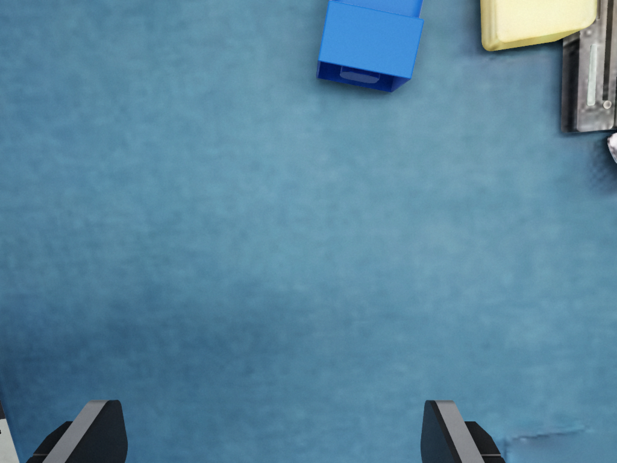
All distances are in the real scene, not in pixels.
Question: So how far is the spot at pixel (154, 317) from the spot at pixel (480, 146)?
Answer: 32.3 cm

Question: distance from camera to the spot at pixel (154, 317)?
Answer: 36.1 cm

Question: Given 10 cm, is the spot at pixel (235, 111) nearer the camera than that? Reply YES or NO.
Answer: NO

Question: Which is the closer of the two, the spot at pixel (480, 146) or the spot at pixel (176, 461)?
Answer: the spot at pixel (480, 146)

Question: How far away from the viewer does the spot at pixel (285, 25) sit?
Answer: 31.1 cm

Question: What distance separates the spot at pixel (601, 175) from the camera?
Answer: 33.5 cm

Question: the spot at pixel (45, 349) further than 80 cm from cam
Reply YES or NO.
Answer: NO

